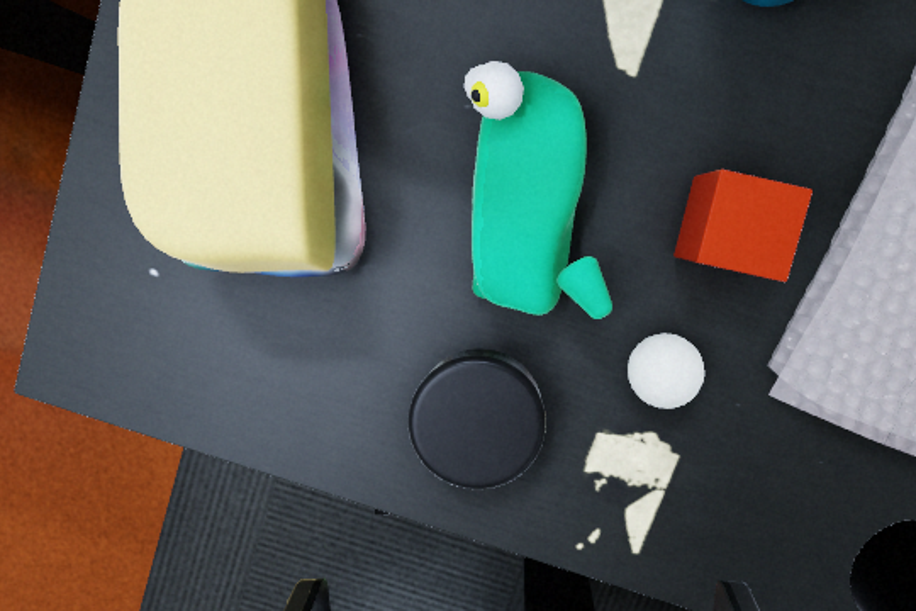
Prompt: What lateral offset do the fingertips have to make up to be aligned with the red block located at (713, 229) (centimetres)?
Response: Maybe 8.9 centimetres to the right.

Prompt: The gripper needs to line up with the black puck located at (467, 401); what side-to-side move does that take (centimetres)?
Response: Close to 2.7 centimetres to the left.

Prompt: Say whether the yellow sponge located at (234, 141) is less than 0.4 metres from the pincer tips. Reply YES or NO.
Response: YES

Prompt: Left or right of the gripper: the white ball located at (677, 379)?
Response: From what I can see, right.

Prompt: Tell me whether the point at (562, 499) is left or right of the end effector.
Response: Right, no doubt.

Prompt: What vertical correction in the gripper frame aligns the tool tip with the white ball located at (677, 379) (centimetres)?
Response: It's 1.4 centimetres down.

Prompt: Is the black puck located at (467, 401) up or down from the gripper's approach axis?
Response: It's down in the gripper's frame.

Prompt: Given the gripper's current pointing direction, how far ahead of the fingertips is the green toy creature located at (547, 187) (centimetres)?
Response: Roughly 14.6 centimetres ahead of the tips.

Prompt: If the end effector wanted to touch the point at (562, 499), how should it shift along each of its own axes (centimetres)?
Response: The gripper should go 2.3 centimetres to the right, 10.2 centimetres down and 17.0 centimetres forward.

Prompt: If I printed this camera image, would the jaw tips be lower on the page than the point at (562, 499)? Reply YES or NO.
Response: YES.

